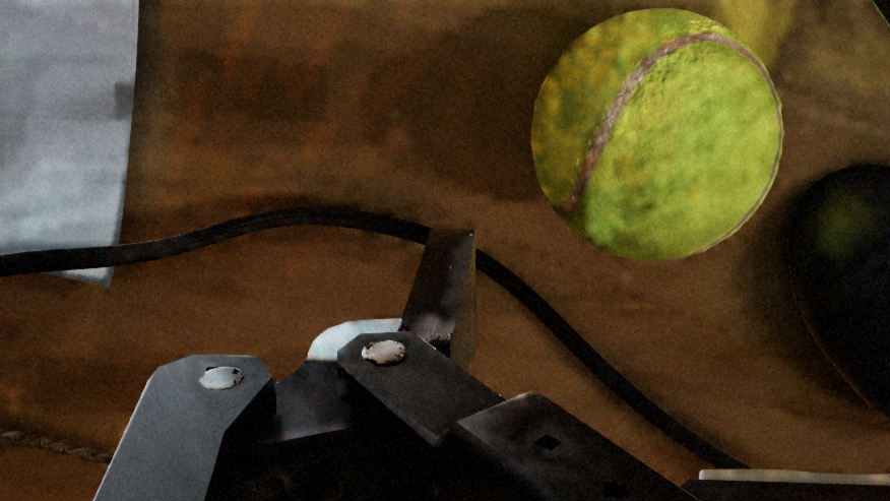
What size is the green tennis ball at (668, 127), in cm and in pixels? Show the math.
Real span ≈ 6.0 cm
Opposite edges: (547, 198), (767, 70)
Span in pixels = √((767 - 547)² + (198 - 70)²) = 255 px
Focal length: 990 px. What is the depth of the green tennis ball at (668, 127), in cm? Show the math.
Distance = focal length · real span / span in pixels = 990 · 6.0 / 255 = 23.3 cm
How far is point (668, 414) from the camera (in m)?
0.349
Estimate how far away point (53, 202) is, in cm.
28.7
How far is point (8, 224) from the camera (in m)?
0.288
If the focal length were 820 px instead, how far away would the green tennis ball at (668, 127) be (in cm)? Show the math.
Distance = focal length · real span / span in pixels = 820 · 6.0 / 255 = 19.3 cm
